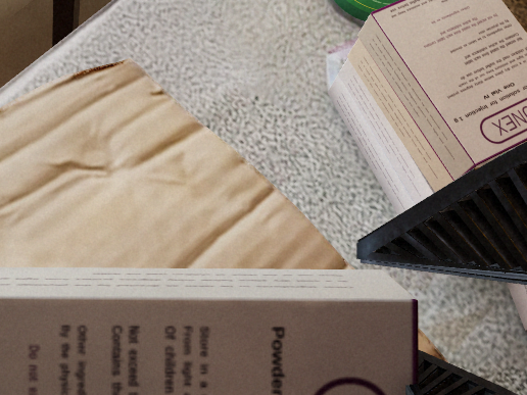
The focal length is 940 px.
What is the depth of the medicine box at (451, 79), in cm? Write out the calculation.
Actual size ≈ 7.9 cm
Endpoints: (407, 110), (524, 31)
Size in the image = √((524 − 407)² + (110 − 31)²) = 141 px
Distance from the camera = focal length × actual size ÷ size in the image = 940 × 7.9 ÷ 141 = 52.7 cm
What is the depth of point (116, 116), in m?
0.363
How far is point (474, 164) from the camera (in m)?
0.477
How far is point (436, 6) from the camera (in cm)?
51.8
